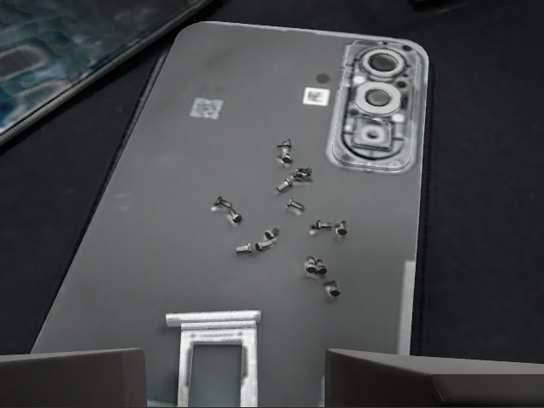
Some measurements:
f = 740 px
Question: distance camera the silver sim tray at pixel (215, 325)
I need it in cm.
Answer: It's 14.8 cm away.

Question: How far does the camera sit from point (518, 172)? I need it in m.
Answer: 0.182 m, roughly.

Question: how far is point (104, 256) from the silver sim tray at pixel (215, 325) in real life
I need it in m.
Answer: Straight line: 0.031 m.

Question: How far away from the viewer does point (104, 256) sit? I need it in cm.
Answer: 16.2 cm.

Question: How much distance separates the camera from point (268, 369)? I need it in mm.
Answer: I'd say 144 mm.

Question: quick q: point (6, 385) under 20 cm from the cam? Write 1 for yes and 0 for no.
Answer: 1

